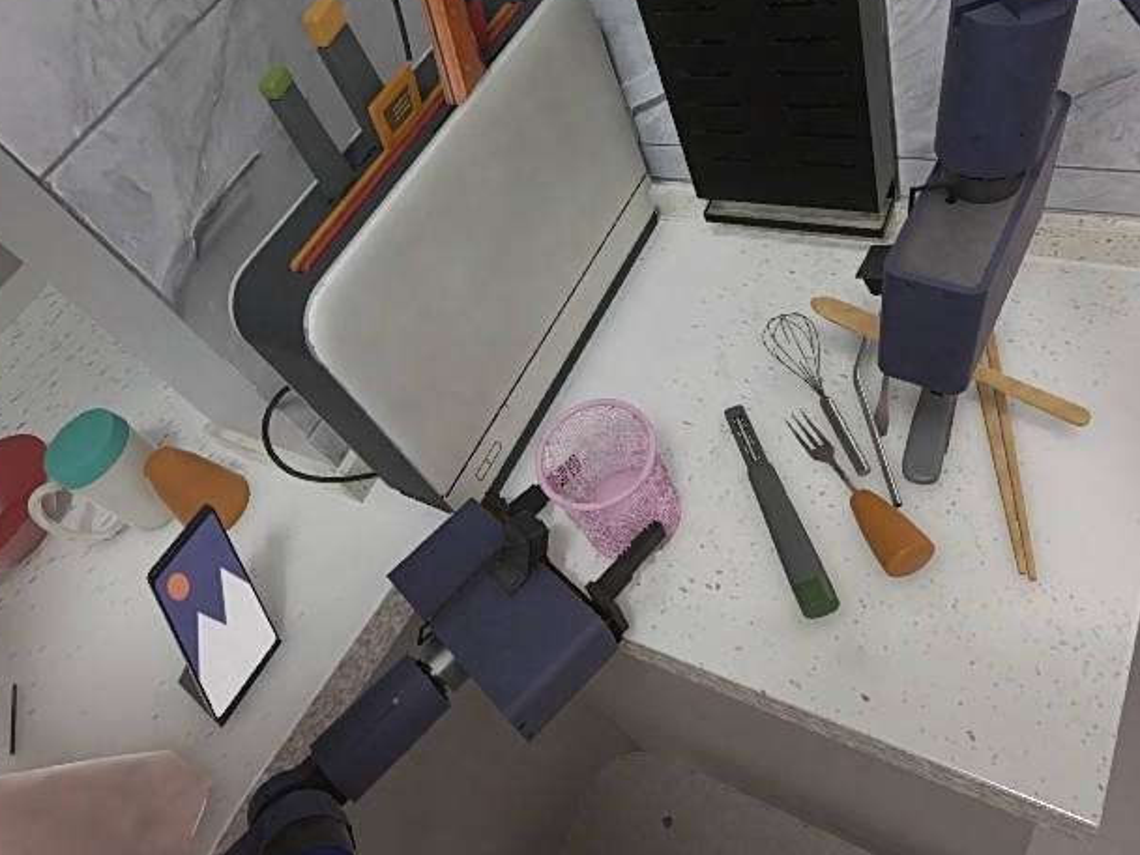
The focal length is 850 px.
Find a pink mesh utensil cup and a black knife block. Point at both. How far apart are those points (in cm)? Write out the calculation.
Pink mesh utensil cup: pixel (616, 489), depth: about 66.1 cm
Black knife block: pixel (852, 186), depth: about 64.0 cm
Gap across the image: about 29.1 cm
Depth gap = 66.1 - 64.0 = 2.1 cm
Total distance = sqrt(gap across the image^2 + depth gap^2) = sqrt(29.1^2 + 2.1^2) = 29.2 cm
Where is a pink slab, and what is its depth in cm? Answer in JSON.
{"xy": [143, 842], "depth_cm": 57.3}
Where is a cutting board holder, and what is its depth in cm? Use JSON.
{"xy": [541, 231], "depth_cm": 67.6}
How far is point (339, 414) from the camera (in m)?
0.597
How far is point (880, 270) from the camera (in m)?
0.500
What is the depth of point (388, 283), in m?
0.551
